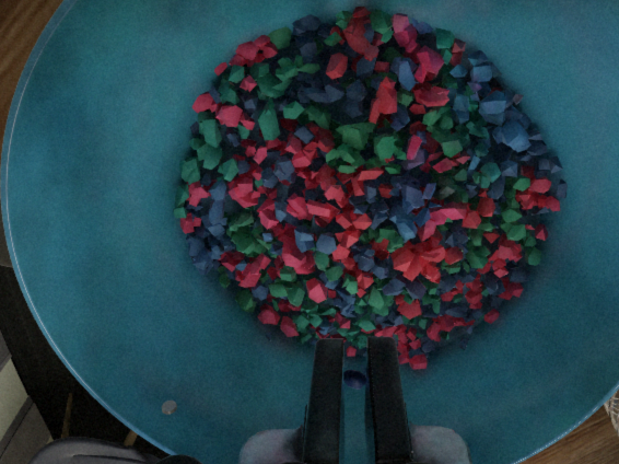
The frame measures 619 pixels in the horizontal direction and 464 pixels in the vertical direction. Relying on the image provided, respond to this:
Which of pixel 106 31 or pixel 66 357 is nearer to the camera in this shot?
pixel 106 31

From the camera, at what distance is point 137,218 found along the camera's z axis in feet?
0.471

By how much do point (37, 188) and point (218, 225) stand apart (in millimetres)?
66

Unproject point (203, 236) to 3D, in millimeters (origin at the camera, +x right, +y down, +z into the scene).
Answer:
(-38, 1, 165)

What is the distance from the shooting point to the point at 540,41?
0.318 ft

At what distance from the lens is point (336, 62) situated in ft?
0.416

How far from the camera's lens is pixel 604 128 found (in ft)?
0.329

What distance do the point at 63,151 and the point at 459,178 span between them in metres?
0.111

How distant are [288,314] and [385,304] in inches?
1.62

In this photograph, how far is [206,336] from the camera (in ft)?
0.530

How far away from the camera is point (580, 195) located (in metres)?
0.121

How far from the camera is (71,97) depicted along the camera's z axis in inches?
3.93

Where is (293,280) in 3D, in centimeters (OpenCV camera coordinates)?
(-0.6, 1.7, 16.7)

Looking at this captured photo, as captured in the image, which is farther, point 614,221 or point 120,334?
point 120,334

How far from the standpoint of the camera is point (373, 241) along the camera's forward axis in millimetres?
153

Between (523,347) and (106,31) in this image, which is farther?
(523,347)

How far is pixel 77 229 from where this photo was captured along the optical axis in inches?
4.85

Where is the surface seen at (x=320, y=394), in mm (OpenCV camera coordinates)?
(2, 33, 92)

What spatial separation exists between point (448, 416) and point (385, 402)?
74 mm

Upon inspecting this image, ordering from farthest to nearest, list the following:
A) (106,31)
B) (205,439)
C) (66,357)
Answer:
(205,439) > (66,357) > (106,31)

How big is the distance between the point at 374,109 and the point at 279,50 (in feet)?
0.118

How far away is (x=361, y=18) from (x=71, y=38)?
7.8cm

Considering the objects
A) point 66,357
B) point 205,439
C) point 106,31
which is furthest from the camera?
point 205,439
